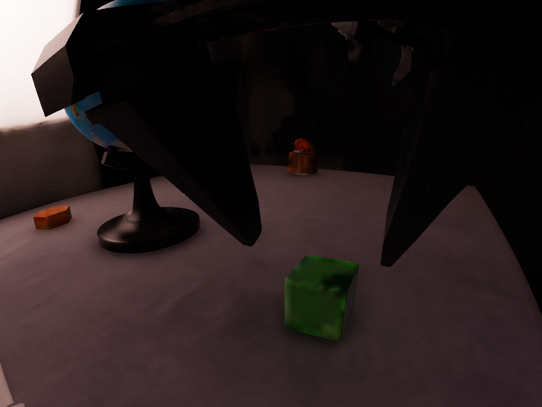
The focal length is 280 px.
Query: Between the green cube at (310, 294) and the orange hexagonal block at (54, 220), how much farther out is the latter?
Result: The orange hexagonal block at (54, 220) sits 15.0 cm further back.
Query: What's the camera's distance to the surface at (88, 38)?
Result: I'd estimate 6.4 cm.
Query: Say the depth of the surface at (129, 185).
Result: Approximately 48.6 cm.
